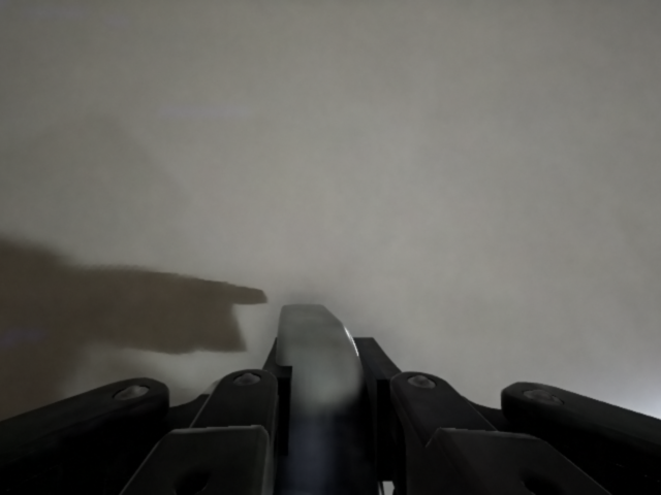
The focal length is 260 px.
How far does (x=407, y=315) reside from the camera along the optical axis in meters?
0.134

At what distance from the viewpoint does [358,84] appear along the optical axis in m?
0.176

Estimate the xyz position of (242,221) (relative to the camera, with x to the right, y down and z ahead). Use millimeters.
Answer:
(-46, -14, 133)

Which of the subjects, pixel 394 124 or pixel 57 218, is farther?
pixel 394 124

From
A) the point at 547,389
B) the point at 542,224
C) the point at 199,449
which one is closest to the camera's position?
the point at 199,449

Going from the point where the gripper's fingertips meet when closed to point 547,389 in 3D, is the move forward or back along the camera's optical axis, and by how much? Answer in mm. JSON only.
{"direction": "back", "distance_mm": 43}

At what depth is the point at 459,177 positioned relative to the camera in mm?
167

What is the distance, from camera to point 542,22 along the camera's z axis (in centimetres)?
23.3

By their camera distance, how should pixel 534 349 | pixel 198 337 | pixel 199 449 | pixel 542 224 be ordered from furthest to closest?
pixel 542 224 → pixel 534 349 → pixel 198 337 → pixel 199 449

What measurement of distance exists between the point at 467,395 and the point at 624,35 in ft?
1.097

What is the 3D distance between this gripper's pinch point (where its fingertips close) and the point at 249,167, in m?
0.108

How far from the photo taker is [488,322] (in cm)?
14.1

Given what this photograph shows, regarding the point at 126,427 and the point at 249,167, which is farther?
the point at 249,167

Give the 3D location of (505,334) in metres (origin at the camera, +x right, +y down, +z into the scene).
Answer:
(0.087, 0.044, 0.140)

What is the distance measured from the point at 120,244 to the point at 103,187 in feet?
0.110

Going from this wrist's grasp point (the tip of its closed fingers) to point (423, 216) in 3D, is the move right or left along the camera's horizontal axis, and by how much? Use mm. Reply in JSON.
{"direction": "right", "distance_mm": 55}

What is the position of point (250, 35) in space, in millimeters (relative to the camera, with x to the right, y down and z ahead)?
(-55, -143, 173)

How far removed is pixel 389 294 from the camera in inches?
5.33

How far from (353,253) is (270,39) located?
158 mm

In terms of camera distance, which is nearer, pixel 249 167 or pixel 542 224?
pixel 249 167

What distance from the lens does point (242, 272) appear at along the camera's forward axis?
125mm

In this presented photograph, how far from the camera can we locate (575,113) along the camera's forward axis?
0.203m

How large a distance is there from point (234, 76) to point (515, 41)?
22.0cm

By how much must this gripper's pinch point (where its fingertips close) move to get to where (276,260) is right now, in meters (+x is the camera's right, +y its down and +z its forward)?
(-0.025, -0.036, 0.035)

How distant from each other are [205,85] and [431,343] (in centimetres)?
19.3

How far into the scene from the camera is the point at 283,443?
0.056 meters

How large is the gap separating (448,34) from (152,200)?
0.790ft
